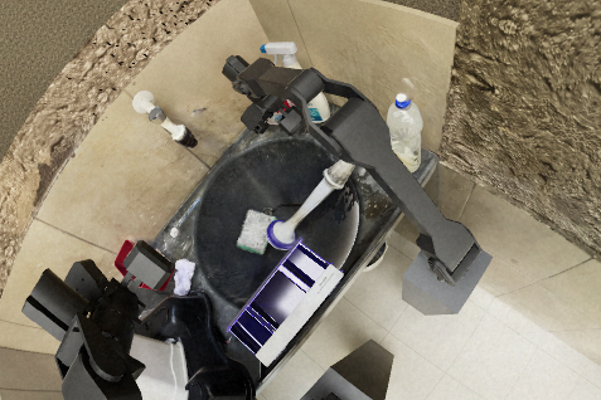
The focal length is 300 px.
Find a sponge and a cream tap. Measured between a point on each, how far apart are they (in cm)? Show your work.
Sponge: at (258, 223), depth: about 84.7 cm
Cream tap: at (187, 136), depth: about 49.8 cm
Offset across the image: about 20.4 cm
Depth offset = 84.7 - 49.8 = 34.9 cm
Straight-line distance = sqrt(offset across the image^2 + depth offset^2) = sqrt(20.4^2 + 34.9^2) = 40.4 cm
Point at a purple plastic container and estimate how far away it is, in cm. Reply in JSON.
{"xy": [262, 328], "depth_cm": 58.0}
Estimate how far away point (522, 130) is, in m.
0.414
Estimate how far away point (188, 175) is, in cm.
73.3
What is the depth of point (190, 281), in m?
0.677
